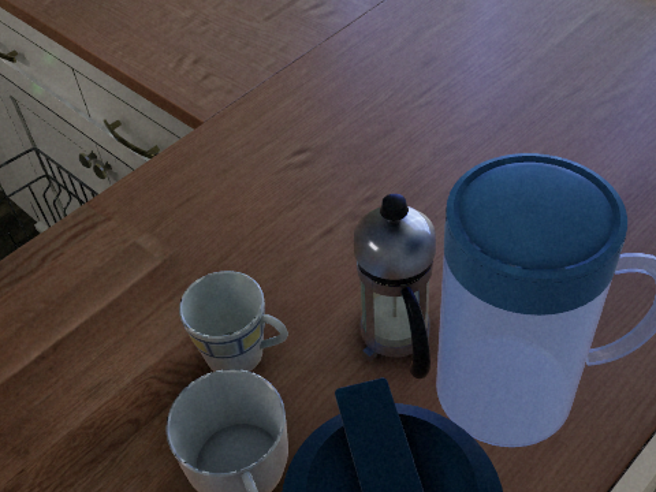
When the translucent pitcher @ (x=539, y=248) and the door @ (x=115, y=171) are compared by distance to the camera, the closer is the translucent pitcher.
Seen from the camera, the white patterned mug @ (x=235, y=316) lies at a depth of 79.5 cm.
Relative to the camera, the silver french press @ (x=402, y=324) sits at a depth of 73.6 cm.
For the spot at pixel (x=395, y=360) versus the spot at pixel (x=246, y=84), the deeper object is the spot at pixel (x=246, y=84).
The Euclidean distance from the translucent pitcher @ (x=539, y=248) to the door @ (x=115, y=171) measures 109.4 cm.
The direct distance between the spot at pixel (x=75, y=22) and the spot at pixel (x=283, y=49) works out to 35.1 cm.
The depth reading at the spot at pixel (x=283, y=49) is 114.3 cm.
